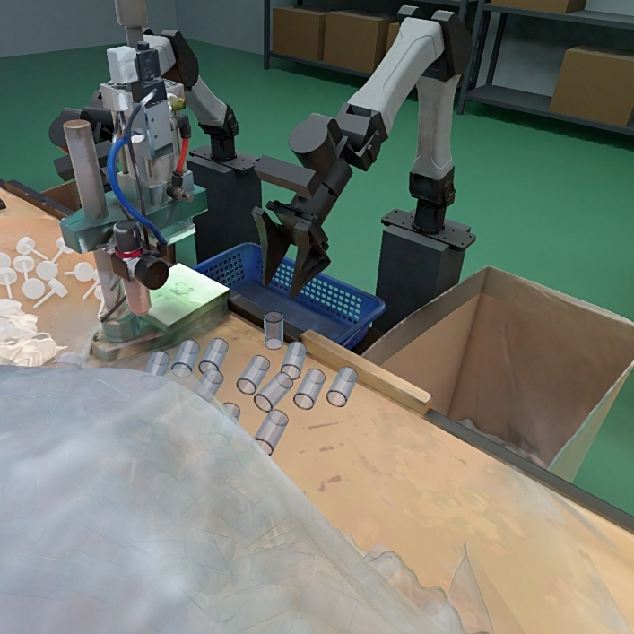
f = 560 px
Query: Let me know the depth of the clear tube near (273, 329).
Result: around 84.5 cm
Query: Let me know the depth of point (603, 359).
Result: around 114.6 cm
Query: Let me know the depth of point (78, 125).
Result: around 66.1 cm
Query: Let me know the depth of point (82, 192).
Result: around 70.3 cm
Query: Let me know the depth of point (256, 212).
Result: around 79.2 cm
Query: Let me know the depth of point (168, 344).
Result: around 86.6 cm
